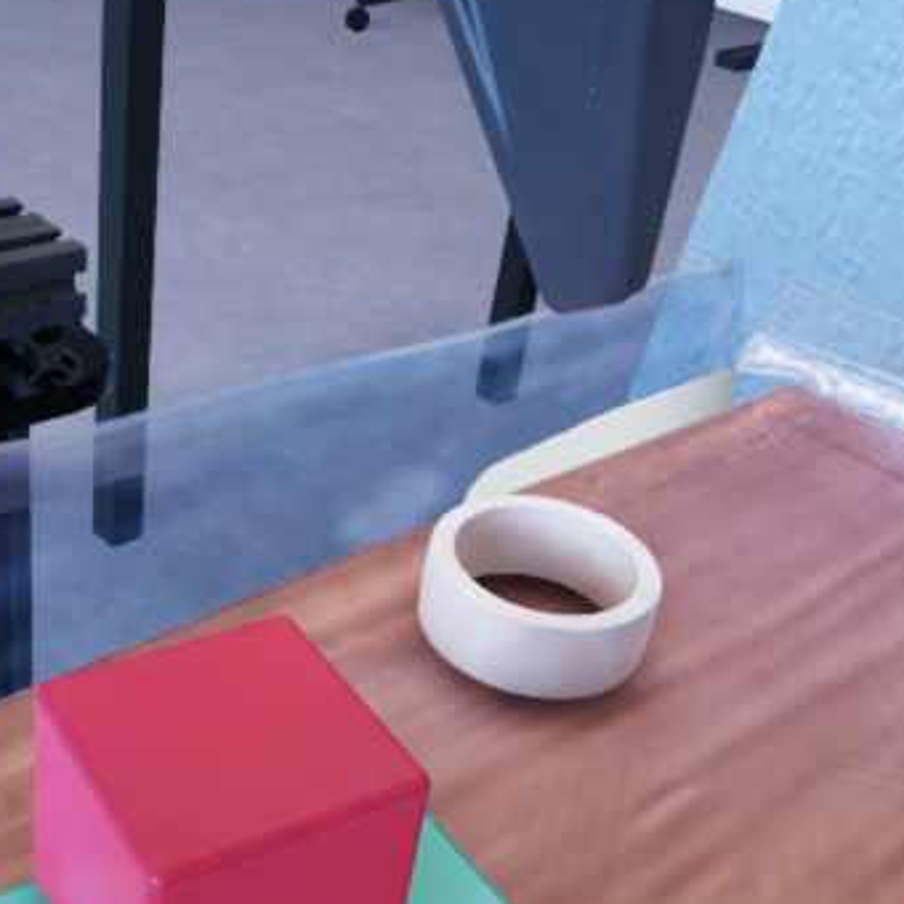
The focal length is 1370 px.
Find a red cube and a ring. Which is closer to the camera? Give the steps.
Red cube: pixel (224, 860), depth ≈ 12.1 cm
Ring: pixel (541, 533), depth ≈ 25.9 cm
Compare the depths: 12.1 < 25.9
Closer to the camera: red cube
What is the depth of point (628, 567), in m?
0.247
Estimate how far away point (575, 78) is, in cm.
9.2
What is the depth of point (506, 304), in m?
1.736
